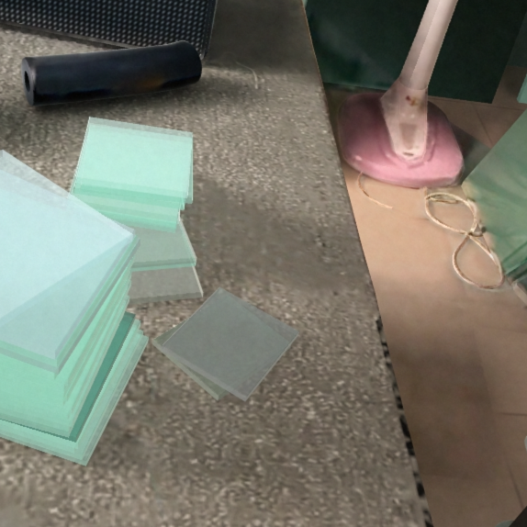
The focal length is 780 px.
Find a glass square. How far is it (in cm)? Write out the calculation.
Pixel: (162, 151)
Edges: (81, 149), (189, 165)
Apparent size = sqrt((189 - 81)^2 + (165 - 149)^2) = 109 px
Real size: about 7.0 cm
Distance = focal length * real size / apparent size = 780 * 7.0 / 109 = 50.1 cm
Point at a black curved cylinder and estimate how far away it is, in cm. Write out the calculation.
Pixel: (45, 78)
Edges: (22, 82), (201, 63)
Apparent size = sqrt((201 - 22)^2 + (82 - 63)^2) = 180 px
Real size: about 15.1 cm
Distance = focal length * real size / apparent size = 780 * 15.1 / 180 = 65.4 cm
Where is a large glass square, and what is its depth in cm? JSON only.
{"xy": [18, 226], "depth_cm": 38.3}
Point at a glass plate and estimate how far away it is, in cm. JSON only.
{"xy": [81, 383], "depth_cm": 39.1}
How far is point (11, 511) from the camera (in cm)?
39.4
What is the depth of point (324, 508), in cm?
42.7
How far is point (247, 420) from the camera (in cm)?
45.8
